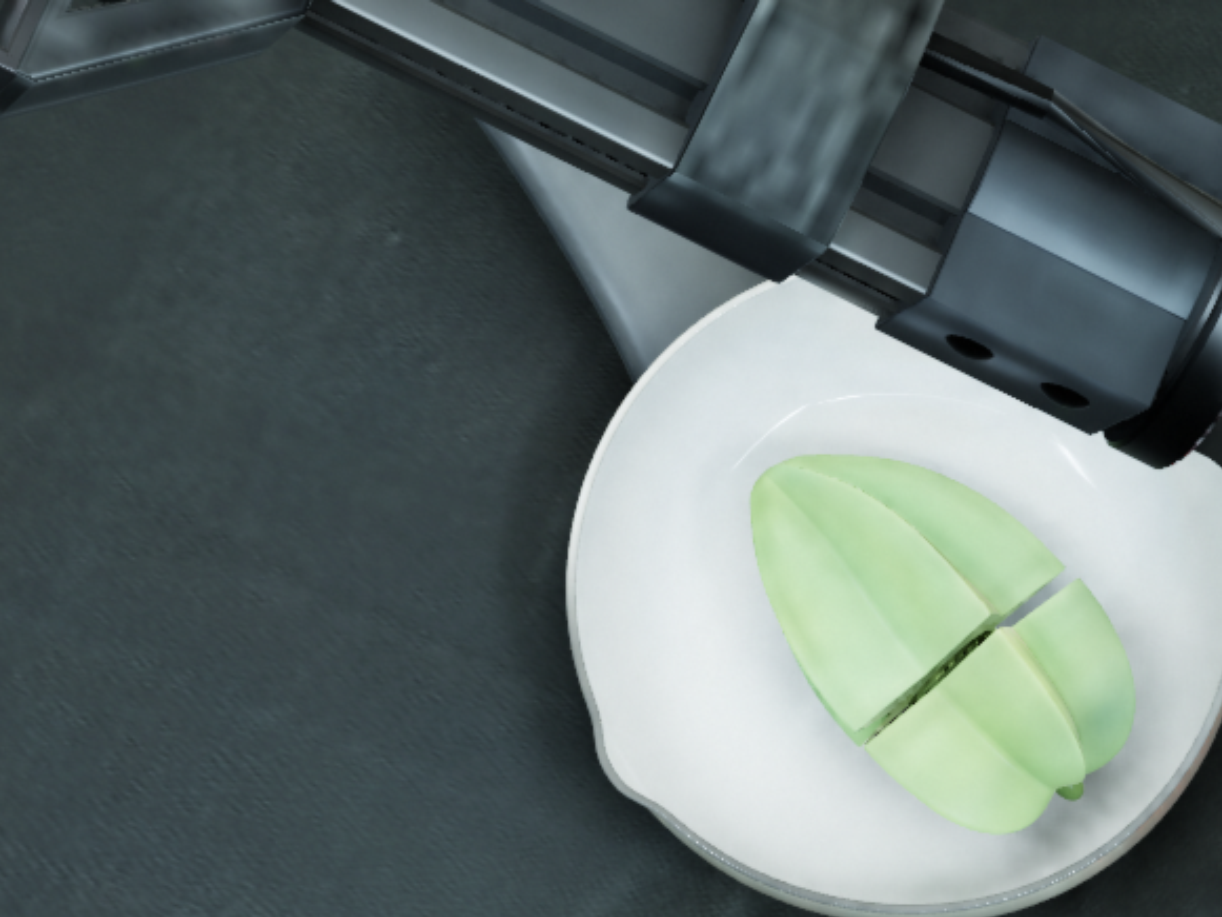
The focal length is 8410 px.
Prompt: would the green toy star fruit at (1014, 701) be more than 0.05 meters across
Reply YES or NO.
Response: NO

